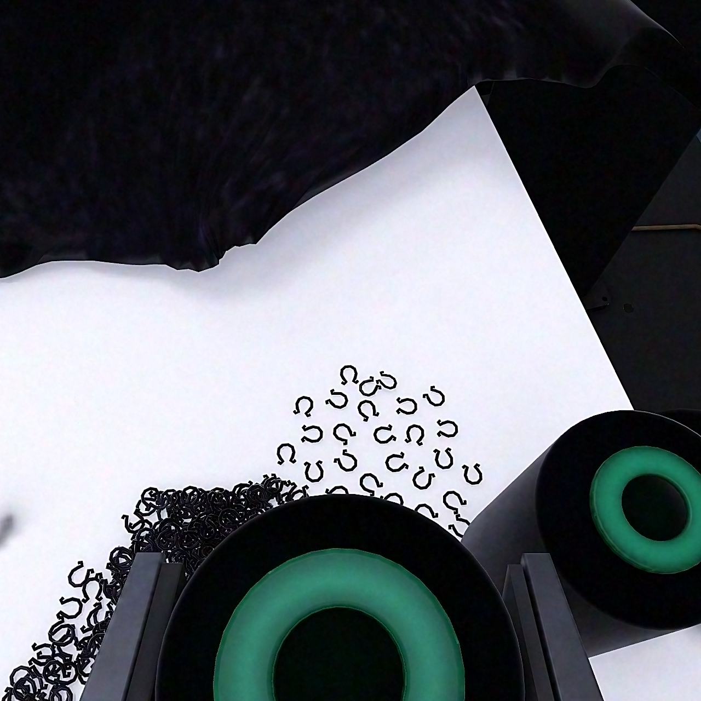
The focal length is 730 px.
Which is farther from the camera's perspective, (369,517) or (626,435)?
(626,435)

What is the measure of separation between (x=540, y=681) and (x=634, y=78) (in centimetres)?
53.3

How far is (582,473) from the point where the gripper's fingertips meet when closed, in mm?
84

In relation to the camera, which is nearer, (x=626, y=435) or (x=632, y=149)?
(x=626, y=435)

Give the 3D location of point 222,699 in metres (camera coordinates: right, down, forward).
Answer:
(-0.015, 0.041, 0.085)

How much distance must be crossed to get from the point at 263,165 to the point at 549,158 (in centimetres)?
39.8

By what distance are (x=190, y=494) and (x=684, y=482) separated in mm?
175

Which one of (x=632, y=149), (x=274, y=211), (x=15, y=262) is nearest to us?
(x=274, y=211)

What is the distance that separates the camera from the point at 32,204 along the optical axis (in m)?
0.298

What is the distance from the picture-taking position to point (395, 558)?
94 mm

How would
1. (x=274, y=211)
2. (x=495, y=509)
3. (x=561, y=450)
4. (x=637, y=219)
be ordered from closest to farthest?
(x=561, y=450) → (x=495, y=509) → (x=274, y=211) → (x=637, y=219)

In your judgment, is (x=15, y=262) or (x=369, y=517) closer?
(x=369, y=517)

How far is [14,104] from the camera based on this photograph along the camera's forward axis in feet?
0.962

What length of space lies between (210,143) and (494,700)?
0.249m

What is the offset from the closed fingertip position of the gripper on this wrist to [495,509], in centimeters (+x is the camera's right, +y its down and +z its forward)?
(4.5, 0.7, 10.5)

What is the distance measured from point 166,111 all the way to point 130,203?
0.040 metres

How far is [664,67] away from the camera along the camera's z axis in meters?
0.342

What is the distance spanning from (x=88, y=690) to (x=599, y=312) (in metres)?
0.858

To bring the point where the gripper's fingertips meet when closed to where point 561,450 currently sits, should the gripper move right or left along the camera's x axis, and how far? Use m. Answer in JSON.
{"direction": "right", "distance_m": 0.053}

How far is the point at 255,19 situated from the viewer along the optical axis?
295 mm

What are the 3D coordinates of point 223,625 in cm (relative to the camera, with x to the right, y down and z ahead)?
(-1.6, 3.4, 9.0)

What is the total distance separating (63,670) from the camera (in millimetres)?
248

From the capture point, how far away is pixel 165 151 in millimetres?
292

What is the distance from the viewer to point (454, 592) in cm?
9.3

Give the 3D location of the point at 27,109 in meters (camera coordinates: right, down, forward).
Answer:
(-0.131, -0.098, 0.294)

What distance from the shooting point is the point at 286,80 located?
29.6 cm

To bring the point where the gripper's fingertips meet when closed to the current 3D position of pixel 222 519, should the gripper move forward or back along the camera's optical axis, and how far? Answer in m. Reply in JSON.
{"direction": "forward", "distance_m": 0.156}
